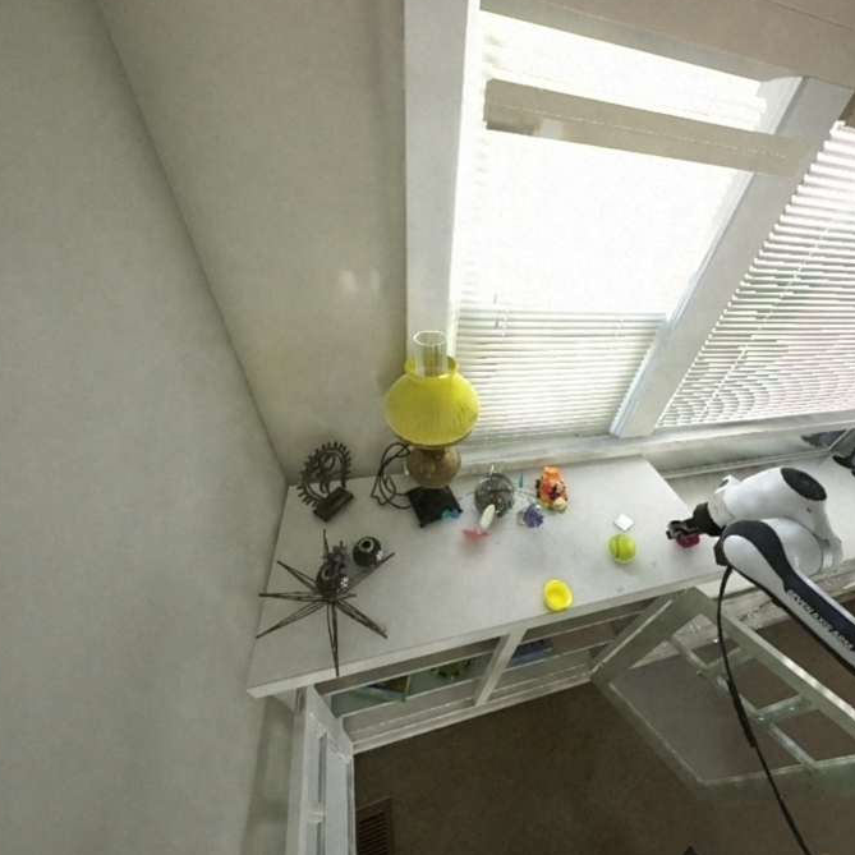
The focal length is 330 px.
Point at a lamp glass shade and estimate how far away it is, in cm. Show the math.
Pixel: (439, 404)
Edge pixels: (386, 400), (478, 400)
Span in pixels = 478 - 386 = 92 px
Actual span ~ 19.2 cm
Depth = focal length * actual span / span in pixels = 330 * 19.2 / 92 = 68.9 cm
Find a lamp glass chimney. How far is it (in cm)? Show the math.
Pixel: (428, 343)
Edge pixels: (430, 331), (430, 377)
Span in pixels = 377 - 331 = 46 px
Actual span ~ 9.2 cm
Depth = focal length * actual span / span in pixels = 330 * 9.2 / 46 = 66.0 cm
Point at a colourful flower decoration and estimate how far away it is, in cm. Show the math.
Pixel: (487, 502)
Edge pixels: (476, 513), (511, 479)
Span in pixels = sqrt((511 - 476)**2 + (513 - 479)**2) = 49 px
Actual span ~ 13.2 cm
Depth = focal length * actual span / span in pixels = 330 * 13.2 / 49 = 88.9 cm
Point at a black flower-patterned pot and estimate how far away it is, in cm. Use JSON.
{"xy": [369, 550], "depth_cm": 74.6}
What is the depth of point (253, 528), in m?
0.67
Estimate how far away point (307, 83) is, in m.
0.46
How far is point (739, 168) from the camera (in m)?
0.57
